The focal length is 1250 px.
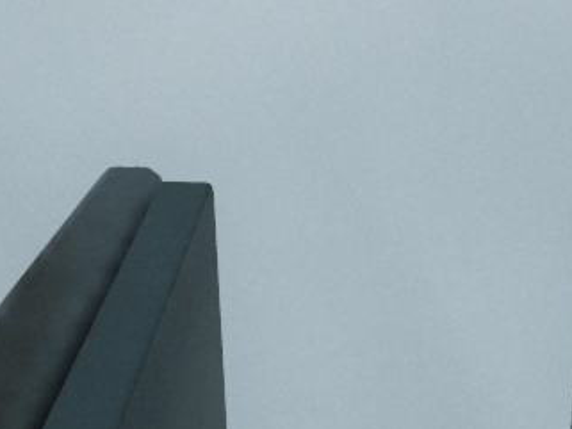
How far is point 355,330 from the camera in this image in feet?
0.506

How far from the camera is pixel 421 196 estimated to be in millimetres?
154

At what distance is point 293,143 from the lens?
15.4 cm

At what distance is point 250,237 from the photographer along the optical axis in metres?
0.154

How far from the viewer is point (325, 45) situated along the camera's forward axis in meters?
0.154

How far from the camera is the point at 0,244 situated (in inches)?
6.12

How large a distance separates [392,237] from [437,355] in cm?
1.6

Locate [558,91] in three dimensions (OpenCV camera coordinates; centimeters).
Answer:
(3.4, -1.5, 15.3)

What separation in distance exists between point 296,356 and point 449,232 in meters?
0.024

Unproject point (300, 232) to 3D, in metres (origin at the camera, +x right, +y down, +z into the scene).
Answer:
(0.002, 0.002, 0.154)

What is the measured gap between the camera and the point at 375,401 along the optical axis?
154mm

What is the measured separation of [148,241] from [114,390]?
16 millimetres

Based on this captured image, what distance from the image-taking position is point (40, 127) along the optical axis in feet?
0.509

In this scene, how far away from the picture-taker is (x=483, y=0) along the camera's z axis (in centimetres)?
15.3

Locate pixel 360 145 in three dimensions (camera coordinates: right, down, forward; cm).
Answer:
(0.9, -0.8, 15.4)
